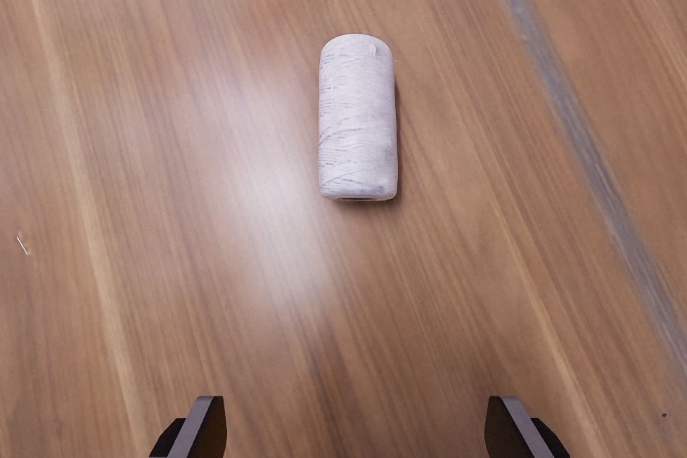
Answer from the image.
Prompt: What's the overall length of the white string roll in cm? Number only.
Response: 9.9

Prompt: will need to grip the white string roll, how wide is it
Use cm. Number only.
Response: 4.8

